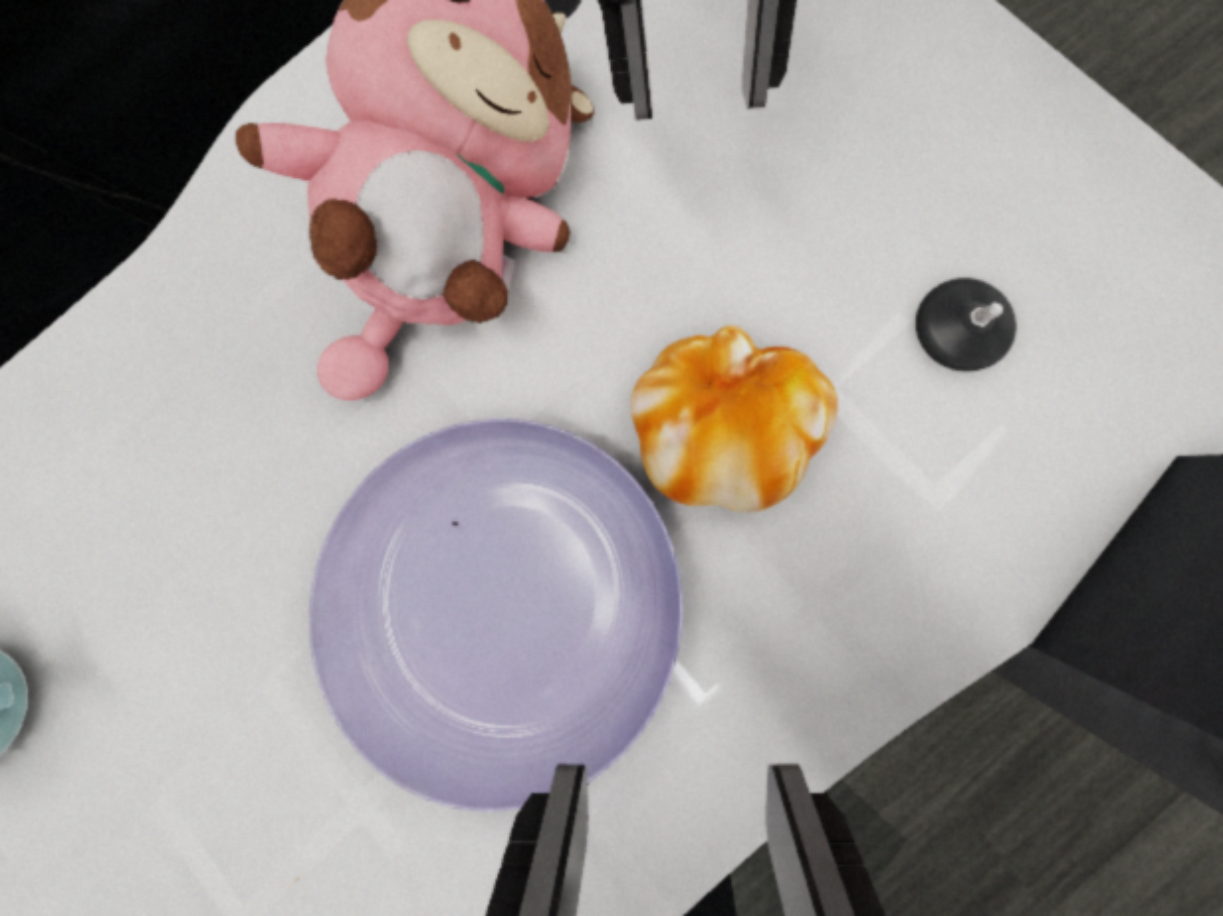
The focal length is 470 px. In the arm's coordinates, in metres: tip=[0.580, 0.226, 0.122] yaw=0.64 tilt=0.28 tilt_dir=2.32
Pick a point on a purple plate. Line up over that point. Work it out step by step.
Purple plate: at (557, 579)
Going straight down, the gripper lands at: (673, 623)
Offset right in the picture: about -0.066 m
Offset up in the picture: about 0.017 m
Picture right, in the arm's axes = (cos(yaw), sin(yaw)) = (cos(0.64), sin(0.64)) = (0.802, 0.597)
Picture up, in the arm's axes = (-sin(yaw), cos(yaw)) = (-0.597, 0.802)
Move = offset right * picture right + offset up * picture up = -0.066 * (0.802, 0.597) + 0.017 * (-0.597, 0.802) = (-0.063, -0.026) m
New position = tip + move = (0.580, 0.226) + (-0.063, -0.026) = (0.517, 0.200) m
Distance to move = sqrt((-0.063)^2 + (-0.026)^2) = 0.068 m
Lined up before the move (within 0.02 m)? 0.068 >= 0.02, so no
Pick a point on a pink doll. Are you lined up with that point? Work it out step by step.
Pink doll: at (415, 22)
Going straight down, the gripper lands at: (673, 623)
Offset right in the picture: about -0.110 m
Offset up in the picture: about 0.273 m
Picture right, in the arm's axes = (cos(yaw), sin(yaw)) = (cos(0.64), sin(0.64)) = (0.802, 0.597)
Picture up, in the arm's axes = (-sin(yaw), cos(yaw)) = (-0.597, 0.802)
Move = offset right * picture right + offset up * picture up = -0.110 * (0.802, 0.597) + 0.273 * (-0.597, 0.802) = (-0.251, 0.153) m
New position = tip + move = (0.580, 0.226) + (-0.251, 0.153) = (0.329, 0.379) m
Distance to move = sqrt((-0.251)^2 + 0.153^2) = 0.294 m
Lined up (within 0.02 m)? 0.294 >= 0.02, so no
